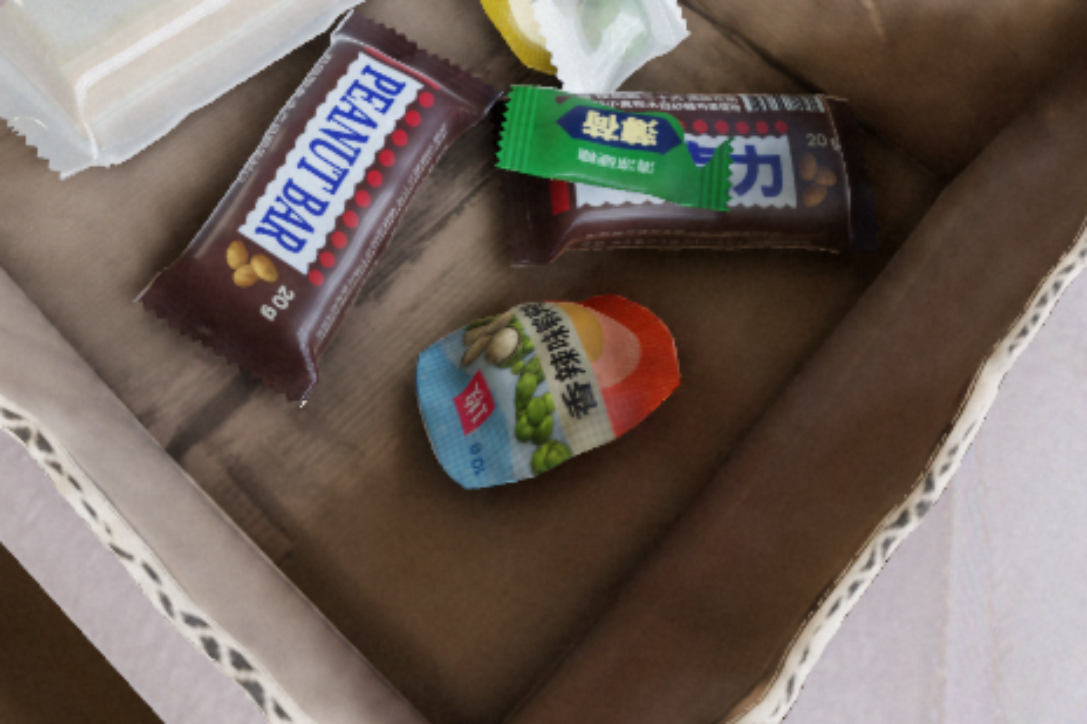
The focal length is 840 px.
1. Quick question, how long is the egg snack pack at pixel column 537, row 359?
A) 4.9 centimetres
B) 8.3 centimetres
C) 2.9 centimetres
A) 4.9 centimetres
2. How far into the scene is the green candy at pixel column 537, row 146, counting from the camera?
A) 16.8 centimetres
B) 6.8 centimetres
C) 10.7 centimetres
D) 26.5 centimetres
A) 16.8 centimetres
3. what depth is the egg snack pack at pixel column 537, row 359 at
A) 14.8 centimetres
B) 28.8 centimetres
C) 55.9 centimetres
A) 14.8 centimetres
